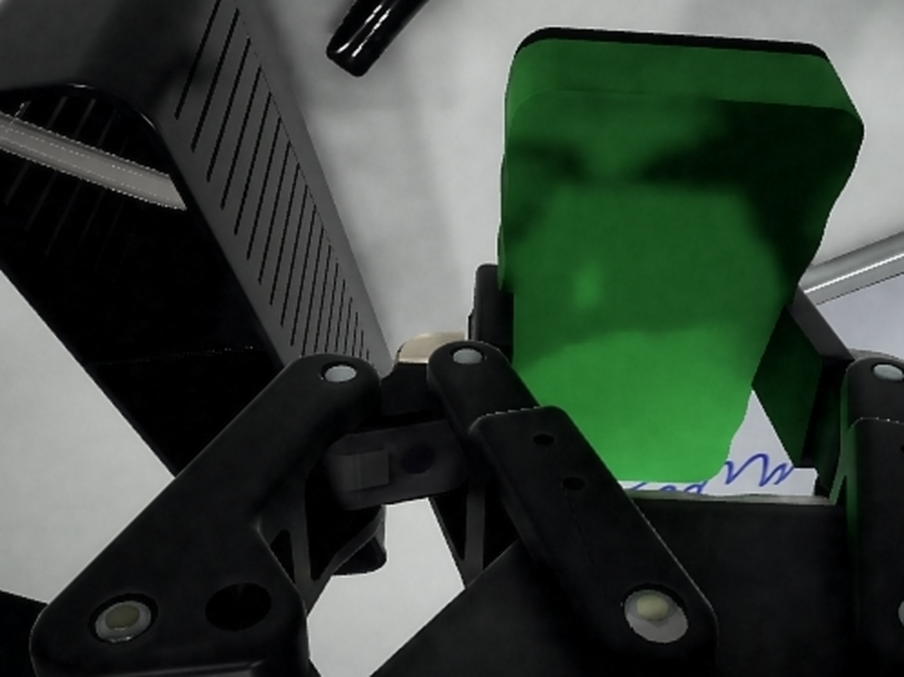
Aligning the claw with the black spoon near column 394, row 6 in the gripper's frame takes 6.3 cm left and 4.4 cm up.
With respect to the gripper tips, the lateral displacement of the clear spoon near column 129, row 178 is 13.4 cm left.
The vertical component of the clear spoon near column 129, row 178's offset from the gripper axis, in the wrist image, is 0.5 cm up.
